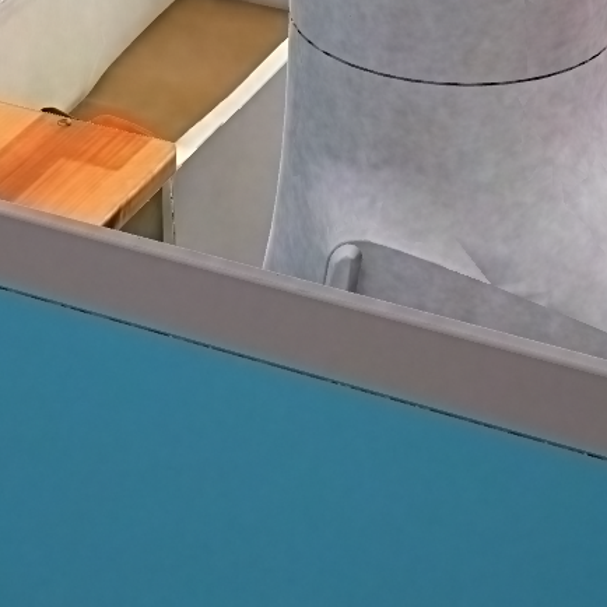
- Pixel 409,265 is further than pixel 297,375 by how much in cm? A rough figure will do. Just the number.
= 15
- Pixel 95,211 is further than pixel 463,241 by how much in cm? A rough figure will do. Just the number.
= 27
- Pixel 9,154 is further than pixel 175,555 by how much in cm? A rough figure will do. Just the number.
= 42
- Guess how far pixel 533,449 is from the lens. Give it in cm. A rough figure will do. Just the number.
= 52
- Tell me the distance between pixel 95,211 and pixel 463,241. Give it in cm. A rough figure will do. Just the number.
= 31
